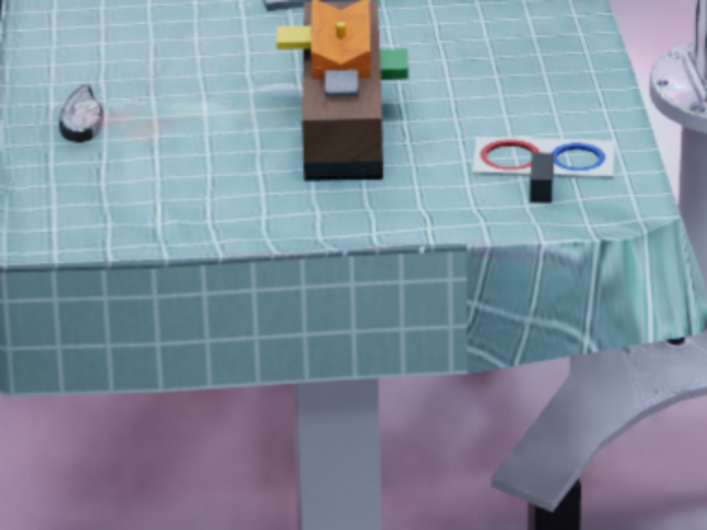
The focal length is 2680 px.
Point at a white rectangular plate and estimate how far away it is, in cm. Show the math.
Position in the image: (545, 169)
Opposite edges: (472, 168), (612, 172)
Span in the image = √((612 − 472)² + (172 − 168)²) = 140 px
Physical span ≈ 12.7 cm
Distance = focal length × physical span ÷ span in the image = 2680 × 12.7 ÷ 140 = 243.1 cm
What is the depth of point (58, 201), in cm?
240.9
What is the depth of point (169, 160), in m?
2.470
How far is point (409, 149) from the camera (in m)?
2.483
